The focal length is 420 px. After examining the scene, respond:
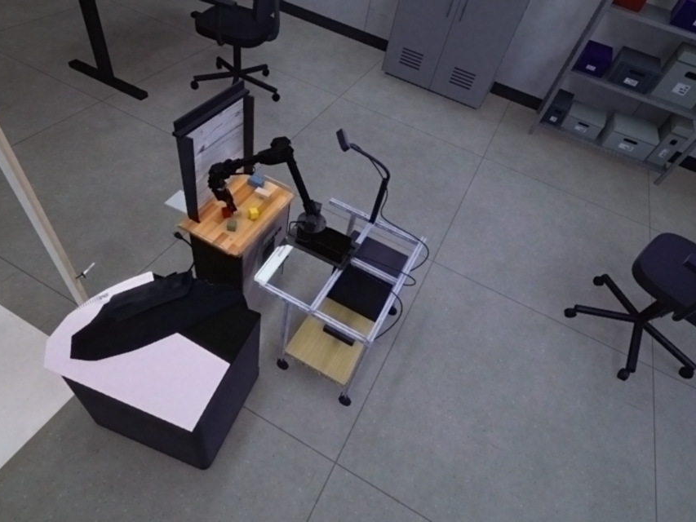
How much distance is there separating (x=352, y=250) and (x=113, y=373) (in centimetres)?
85.9

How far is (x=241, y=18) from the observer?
9.118 feet

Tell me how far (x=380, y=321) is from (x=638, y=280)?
4.229 feet

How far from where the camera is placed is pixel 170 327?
4.113ft

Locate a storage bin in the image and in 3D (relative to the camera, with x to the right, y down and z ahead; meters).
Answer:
(215,422), at (-0.423, 0.518, 1.317)

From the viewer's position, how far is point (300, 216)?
145.7 cm

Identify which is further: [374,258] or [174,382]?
[374,258]

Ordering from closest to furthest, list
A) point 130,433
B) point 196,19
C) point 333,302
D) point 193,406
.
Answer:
point 193,406
point 130,433
point 333,302
point 196,19

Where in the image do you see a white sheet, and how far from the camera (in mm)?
(174, 372), 1187 mm

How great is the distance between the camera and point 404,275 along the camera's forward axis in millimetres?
1529

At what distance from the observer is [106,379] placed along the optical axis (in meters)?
1.14

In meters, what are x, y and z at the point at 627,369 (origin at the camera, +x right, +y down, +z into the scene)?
(1.321, 0.513, 2.036)

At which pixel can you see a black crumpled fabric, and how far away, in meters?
(138, 325), 1.227 meters

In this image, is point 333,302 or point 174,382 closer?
point 174,382

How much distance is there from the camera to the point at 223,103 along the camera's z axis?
1.37 metres

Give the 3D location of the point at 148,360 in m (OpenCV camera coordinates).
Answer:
(-0.583, 0.292, 1.193)

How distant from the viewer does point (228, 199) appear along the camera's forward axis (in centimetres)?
145.9

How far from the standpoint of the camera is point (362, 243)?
1679 mm

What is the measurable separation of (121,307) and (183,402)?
0.37 metres

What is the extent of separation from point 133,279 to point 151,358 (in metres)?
0.30
